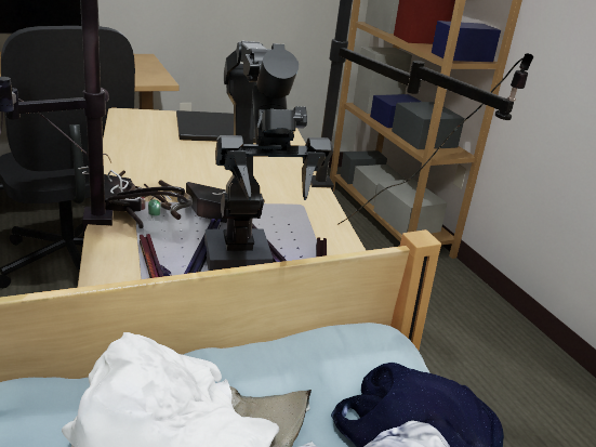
<question>Is the white cloth at 145,436 nearer to the point the photo was taken from than the spot at pixel 187,117?</question>
<answer>Yes.</answer>
<question>Who's closer to the camera, the spot at pixel 66,132 or the spot at pixel 230,221?</question>
<answer>The spot at pixel 230,221.</answer>
<question>How far does the spot at pixel 490,384 lie from the point of view of this shot? Round it.</question>
<answer>239 centimeters.</answer>
<question>Camera-to-spot at pixel 438,362 range? Round it.</question>
<answer>248 centimeters.</answer>
